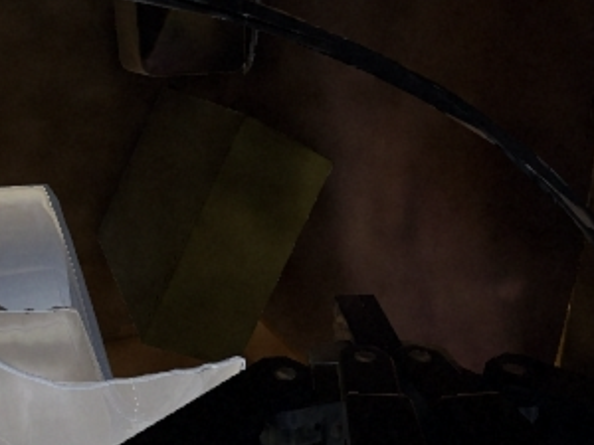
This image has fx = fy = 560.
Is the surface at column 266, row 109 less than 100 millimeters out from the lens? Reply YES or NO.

NO.

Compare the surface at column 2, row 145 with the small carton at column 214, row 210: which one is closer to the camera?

The small carton at column 214, row 210.

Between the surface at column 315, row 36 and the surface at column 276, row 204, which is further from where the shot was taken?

The surface at column 276, row 204.

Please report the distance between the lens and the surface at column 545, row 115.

136 millimeters.

